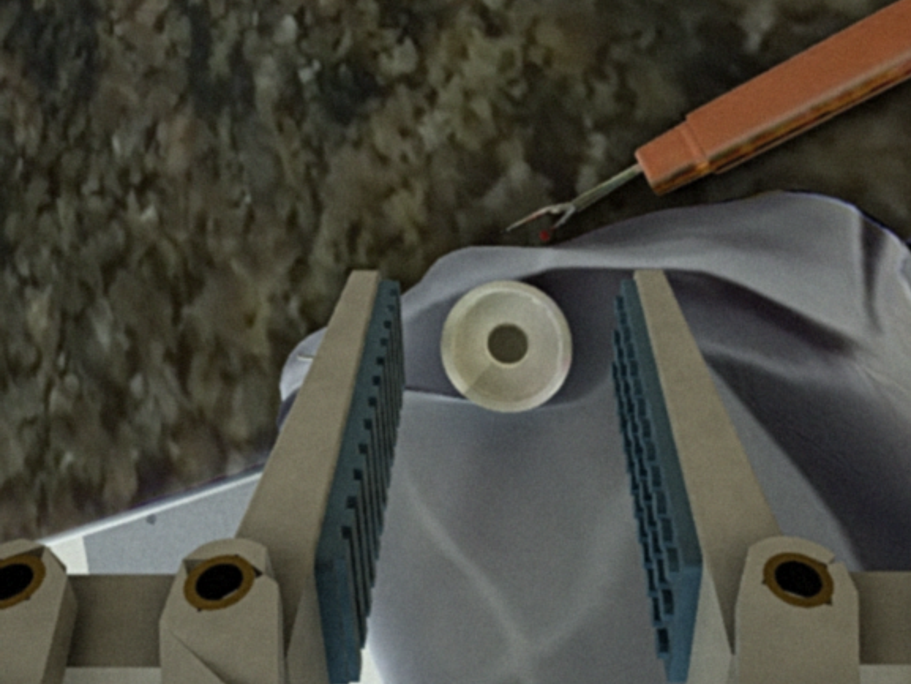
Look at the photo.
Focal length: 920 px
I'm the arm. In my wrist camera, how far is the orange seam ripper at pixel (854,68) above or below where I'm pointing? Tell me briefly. It's 18 millimeters up.
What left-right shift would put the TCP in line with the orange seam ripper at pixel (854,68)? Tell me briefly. Maybe 75 millimeters right.
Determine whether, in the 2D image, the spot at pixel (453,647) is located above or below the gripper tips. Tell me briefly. In the 2D image, the spot at pixel (453,647) is below the gripper tips.
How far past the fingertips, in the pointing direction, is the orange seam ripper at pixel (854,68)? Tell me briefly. Estimated 74 millimeters.
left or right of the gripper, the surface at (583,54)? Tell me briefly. From what I can see, right.
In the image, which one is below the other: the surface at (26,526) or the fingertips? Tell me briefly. The surface at (26,526) appears below the fingertips in the image.
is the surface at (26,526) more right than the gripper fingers no
